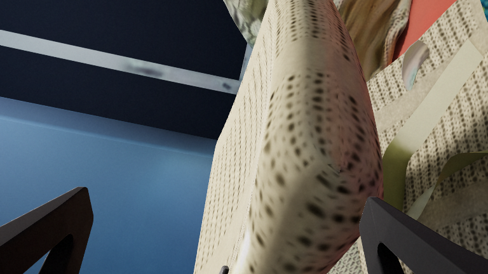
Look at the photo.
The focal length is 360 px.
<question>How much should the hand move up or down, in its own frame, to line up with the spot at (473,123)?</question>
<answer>Go 13.4 centimeters down.</answer>
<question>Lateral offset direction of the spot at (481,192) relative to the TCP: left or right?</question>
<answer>I'm going with right.</answer>
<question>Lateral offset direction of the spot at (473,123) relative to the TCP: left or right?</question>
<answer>I'm going with right.</answer>
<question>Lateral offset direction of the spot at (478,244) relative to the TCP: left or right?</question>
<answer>I'm going with right.</answer>
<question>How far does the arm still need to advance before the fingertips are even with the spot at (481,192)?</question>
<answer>About 22.1 centimeters, forward only.</answer>
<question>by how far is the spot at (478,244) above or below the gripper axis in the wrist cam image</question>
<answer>23.0 centimeters down.</answer>
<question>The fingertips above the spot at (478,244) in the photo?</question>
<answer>Yes.</answer>
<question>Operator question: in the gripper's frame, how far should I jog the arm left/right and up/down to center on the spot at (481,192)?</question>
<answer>It's 28.0 centimeters right and 18.4 centimeters down.</answer>
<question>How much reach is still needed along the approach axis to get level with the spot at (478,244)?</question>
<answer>Approx. 18.6 centimeters.</answer>
